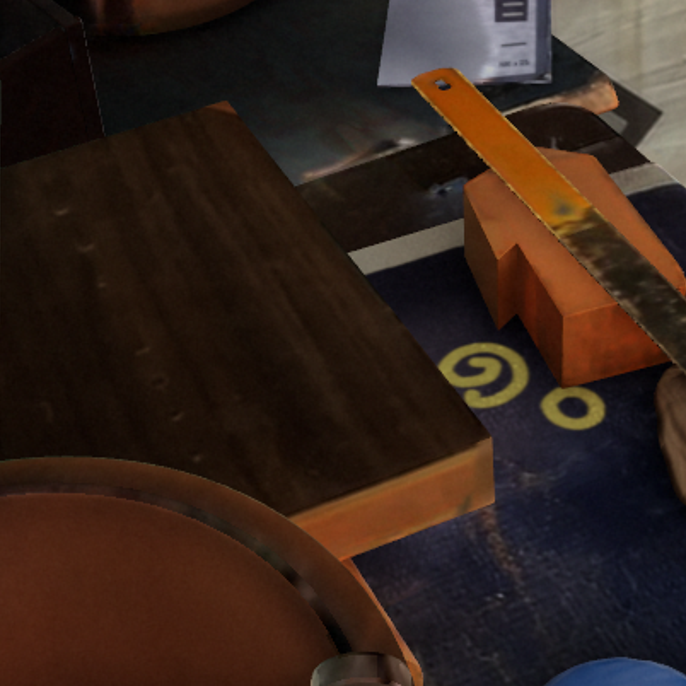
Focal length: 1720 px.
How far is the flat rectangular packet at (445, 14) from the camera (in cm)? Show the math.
Physical size ≈ 9.1 cm
Opposite edges: (387, 16), (551, 13)
Size in the image = √((551 − 387)² + (16 − 13)²) = 164 px
Depth = focal length × physical size / size in the image = 1720 × 9.1 / 164 = 95.4 cm
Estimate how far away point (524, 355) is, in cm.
72.4
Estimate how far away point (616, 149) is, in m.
0.84
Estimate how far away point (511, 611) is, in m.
0.61
